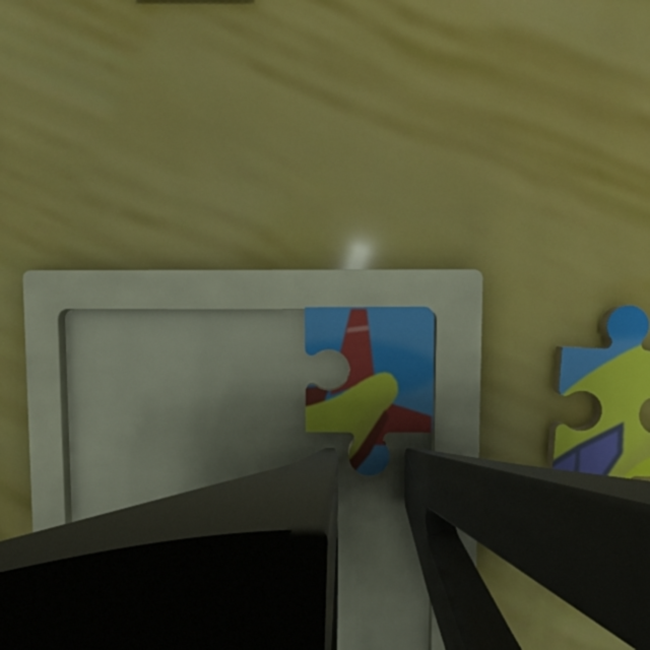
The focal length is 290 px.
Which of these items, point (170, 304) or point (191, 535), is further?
point (170, 304)

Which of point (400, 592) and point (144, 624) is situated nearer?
point (144, 624)

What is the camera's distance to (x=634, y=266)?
0.070 meters

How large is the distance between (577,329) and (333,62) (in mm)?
89

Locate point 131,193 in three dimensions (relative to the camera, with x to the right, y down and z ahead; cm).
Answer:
(-4.9, -3.3, 7.3)

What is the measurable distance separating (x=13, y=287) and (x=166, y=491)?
0.214 feet

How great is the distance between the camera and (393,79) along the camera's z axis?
0.230 feet

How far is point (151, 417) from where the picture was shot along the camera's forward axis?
0.072 meters

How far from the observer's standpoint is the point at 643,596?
0.064 feet

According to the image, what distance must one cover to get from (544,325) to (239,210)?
8.1 centimetres

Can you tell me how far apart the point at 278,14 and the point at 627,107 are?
0.285 ft

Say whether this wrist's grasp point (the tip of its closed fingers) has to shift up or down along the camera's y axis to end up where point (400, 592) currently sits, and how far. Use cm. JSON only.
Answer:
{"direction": "down", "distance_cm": 3.0}

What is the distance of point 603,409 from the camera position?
69mm

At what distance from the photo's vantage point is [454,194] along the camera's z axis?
7.1 centimetres

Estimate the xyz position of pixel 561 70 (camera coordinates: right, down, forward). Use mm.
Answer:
(57, -61, 69)

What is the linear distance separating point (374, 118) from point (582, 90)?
1.97 inches

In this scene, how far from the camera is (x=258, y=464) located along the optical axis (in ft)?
0.236

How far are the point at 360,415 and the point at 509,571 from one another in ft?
0.188

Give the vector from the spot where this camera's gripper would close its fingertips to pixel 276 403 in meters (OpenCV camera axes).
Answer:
(-0.023, -0.018, 0.000)

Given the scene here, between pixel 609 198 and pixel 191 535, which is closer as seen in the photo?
pixel 191 535

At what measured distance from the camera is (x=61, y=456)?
7.1cm

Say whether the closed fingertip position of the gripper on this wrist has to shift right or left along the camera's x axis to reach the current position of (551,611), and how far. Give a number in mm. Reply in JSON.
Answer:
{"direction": "right", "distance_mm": 48}

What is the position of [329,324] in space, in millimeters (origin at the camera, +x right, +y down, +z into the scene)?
(1, 0, 68)

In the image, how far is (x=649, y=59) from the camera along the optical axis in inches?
2.70

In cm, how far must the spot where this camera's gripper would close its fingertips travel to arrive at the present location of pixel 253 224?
6.9
